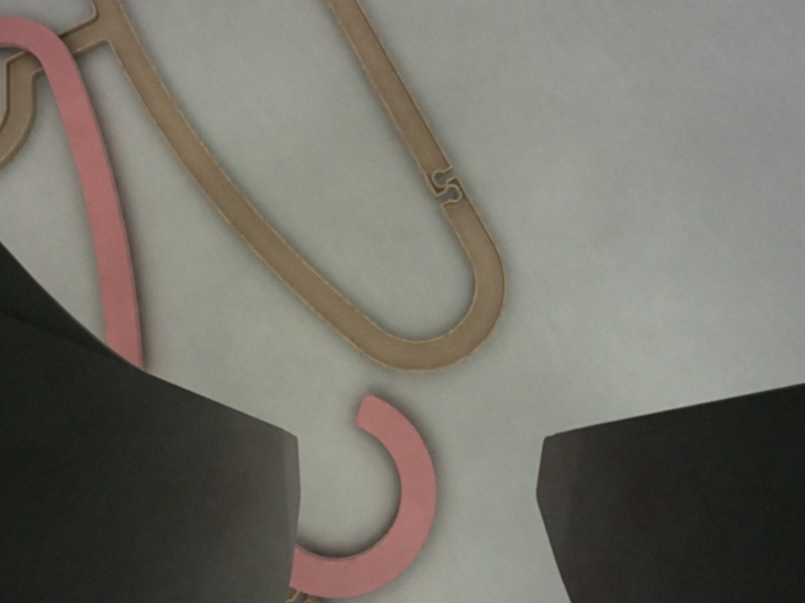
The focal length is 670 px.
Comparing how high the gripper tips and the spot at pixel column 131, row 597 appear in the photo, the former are higher.
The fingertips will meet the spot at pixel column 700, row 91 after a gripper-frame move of 13.9 cm to the right, 1.4 cm up and 22.4 cm forward.
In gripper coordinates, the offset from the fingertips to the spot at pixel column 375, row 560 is 0.4 cm to the left, 14.1 cm down and 10.7 cm forward.
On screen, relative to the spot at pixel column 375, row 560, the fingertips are higher.
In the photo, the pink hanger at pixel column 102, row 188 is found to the left of the gripper.
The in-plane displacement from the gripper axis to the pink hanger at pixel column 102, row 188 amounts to 12.4 cm to the left and 2.4 cm down.
